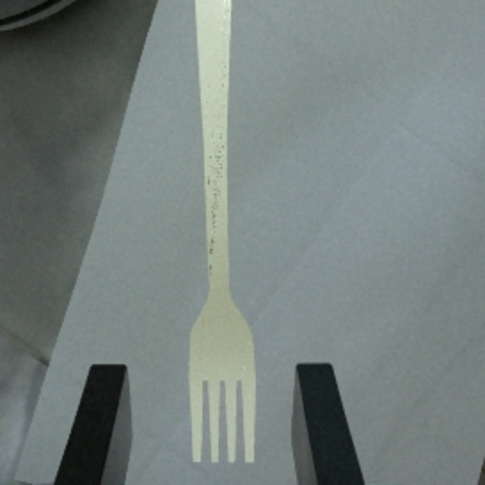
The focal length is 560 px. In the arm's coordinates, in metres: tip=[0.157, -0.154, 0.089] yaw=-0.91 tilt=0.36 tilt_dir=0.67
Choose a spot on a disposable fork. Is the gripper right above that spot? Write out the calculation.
Disposable fork: pixel (224, 361)
Spot straight below the gripper: (214, 297)
Error right in the image ≈ 0.004 m
Error up in the image ≈ -0.024 m
Image right, in the arm's axes = (cos(yaw), sin(yaw)) = (cos(-0.91), sin(-0.91)) = (0.614, -0.790)
Image up, in the arm's axes = (-sin(yaw), cos(yaw)) = (0.790, 0.614)
Move = error right · image right + error up · image up = 0.004 · (0.614, -0.790) + (-0.024) · (0.790, 0.614) = (-0.017, -0.018) m
Goal = tip + move = (0.157, -0.154) + (-0.017, -0.018) = (0.140, -0.172) m
Length of the move = √((-0.017)² + (-0.018)²) = 0.025 m
Lined up (within 0.02 m)? 0.025 ≥ 0.02, so no
